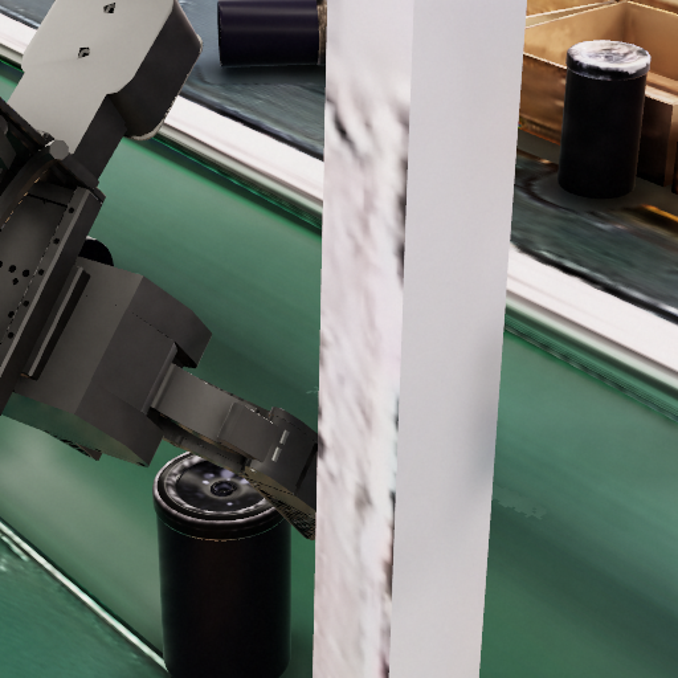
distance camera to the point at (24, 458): 0.922 m
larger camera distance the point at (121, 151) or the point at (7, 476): The point at (121, 151)
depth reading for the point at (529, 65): 1.346 m
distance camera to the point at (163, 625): 0.753 m
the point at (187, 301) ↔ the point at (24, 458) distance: 0.210 m
